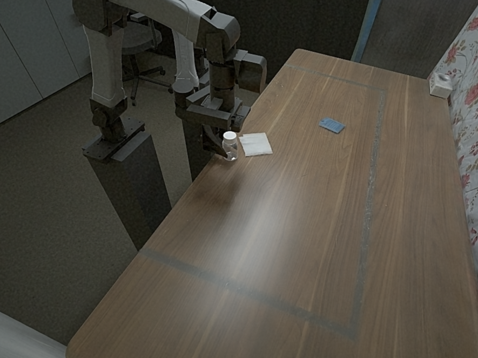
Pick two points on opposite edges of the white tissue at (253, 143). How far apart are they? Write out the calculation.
Physical span ≈ 8.9 cm
Edge pixels: (242, 145), (268, 142)
Span in pixels = √((268 − 242)² + (145 − 142)²) = 26 px
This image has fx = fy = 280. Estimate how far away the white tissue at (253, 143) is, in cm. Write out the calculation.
Depth = focal length × physical span ÷ span in pixels = 280 × 8.9 ÷ 26 = 95.8 cm
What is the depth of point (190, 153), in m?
1.447
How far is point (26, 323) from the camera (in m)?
1.266
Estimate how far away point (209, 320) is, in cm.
53.5
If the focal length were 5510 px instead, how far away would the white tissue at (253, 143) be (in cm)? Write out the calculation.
Depth = focal length × physical span ÷ span in pixels = 5510 × 8.9 ÷ 26 = 1886.1 cm
